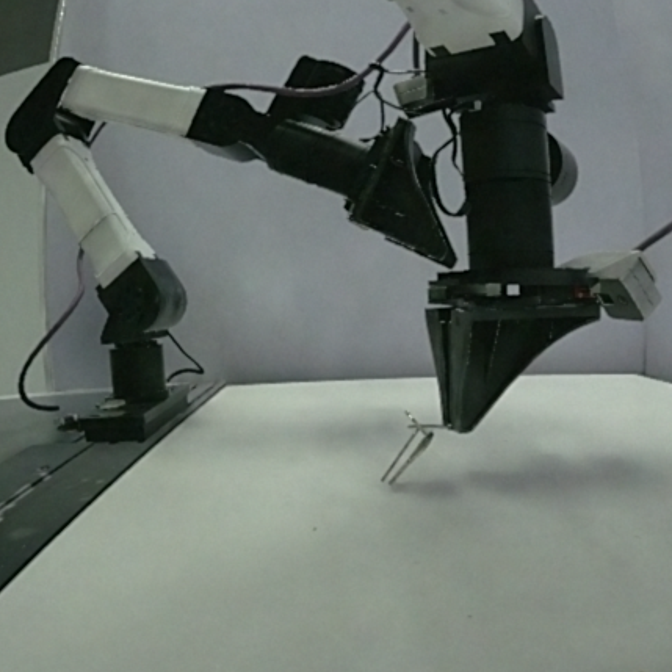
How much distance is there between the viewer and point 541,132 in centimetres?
30.4

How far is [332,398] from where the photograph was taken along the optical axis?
0.663m

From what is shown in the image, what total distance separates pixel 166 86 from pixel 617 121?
0.800 m

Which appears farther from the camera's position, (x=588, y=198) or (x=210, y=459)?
(x=588, y=198)

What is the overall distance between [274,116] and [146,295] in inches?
8.57

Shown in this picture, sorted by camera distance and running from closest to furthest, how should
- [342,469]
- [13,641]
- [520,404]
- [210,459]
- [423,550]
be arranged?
[13,641], [423,550], [342,469], [210,459], [520,404]

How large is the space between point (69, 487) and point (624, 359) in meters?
0.909

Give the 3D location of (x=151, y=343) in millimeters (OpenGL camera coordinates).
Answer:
(-198, -4, -553)

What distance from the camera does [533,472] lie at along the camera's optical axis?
0.334 meters

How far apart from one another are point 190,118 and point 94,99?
133mm

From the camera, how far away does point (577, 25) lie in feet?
2.828

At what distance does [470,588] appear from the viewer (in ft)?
0.622

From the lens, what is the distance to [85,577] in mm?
207

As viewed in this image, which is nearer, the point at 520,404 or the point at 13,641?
the point at 13,641

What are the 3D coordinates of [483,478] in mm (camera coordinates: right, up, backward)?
(95, -91, -327)

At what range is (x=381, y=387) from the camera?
2.431 ft

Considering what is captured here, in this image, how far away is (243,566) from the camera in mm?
219

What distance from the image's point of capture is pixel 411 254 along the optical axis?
0.865 m

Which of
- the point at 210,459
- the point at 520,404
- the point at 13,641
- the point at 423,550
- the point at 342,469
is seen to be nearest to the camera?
the point at 13,641

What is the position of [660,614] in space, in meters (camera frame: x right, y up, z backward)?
(0.120, -0.098, -0.151)

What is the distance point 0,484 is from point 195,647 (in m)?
0.273

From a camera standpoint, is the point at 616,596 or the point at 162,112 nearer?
the point at 616,596

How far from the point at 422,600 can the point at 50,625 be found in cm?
14.8
